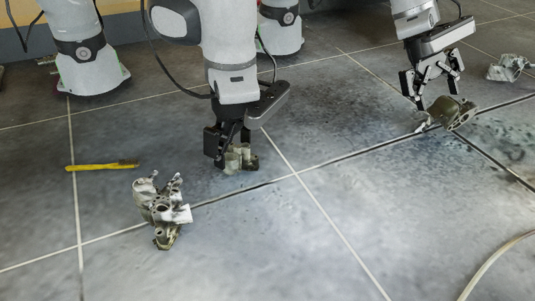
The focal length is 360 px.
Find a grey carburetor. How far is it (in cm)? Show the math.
Position in the image: (510, 63)
Endpoints: (508, 81), (511, 53)
Size in the image = √((511 - 508)² + (81 - 53)²) = 28 px
True size ≈ 7.7 cm
Depth = focal length × true size / size in the image = 360 × 7.7 / 28 = 99.0 cm
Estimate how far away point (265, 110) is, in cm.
56.9
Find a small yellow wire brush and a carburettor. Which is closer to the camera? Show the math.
Small yellow wire brush: at (118, 165), depth ≈ 74.9 cm
Carburettor: at (153, 198), depth ≈ 61.3 cm
Comparison: 61.3 < 74.9
Closer to the camera: carburettor
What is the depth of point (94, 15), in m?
0.857
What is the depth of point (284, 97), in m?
0.623
